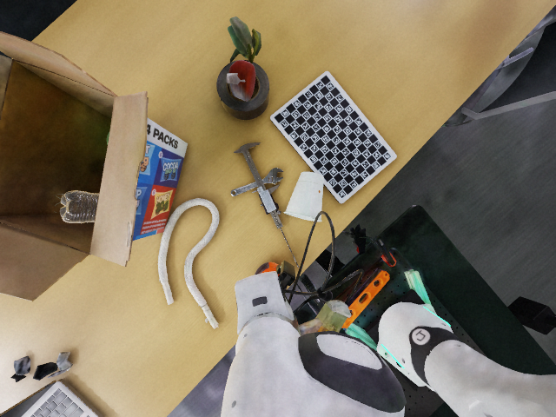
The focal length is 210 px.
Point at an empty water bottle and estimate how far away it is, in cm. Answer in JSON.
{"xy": [76, 201], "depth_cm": 37.1}
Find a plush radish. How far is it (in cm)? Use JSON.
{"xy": [244, 41], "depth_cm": 47.2}
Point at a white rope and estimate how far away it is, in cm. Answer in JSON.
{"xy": [175, 215], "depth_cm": 52.4}
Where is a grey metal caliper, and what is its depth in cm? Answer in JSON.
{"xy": [269, 201], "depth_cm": 53.8}
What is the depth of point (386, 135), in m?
0.567
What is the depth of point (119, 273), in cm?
53.2
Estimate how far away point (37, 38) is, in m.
0.527
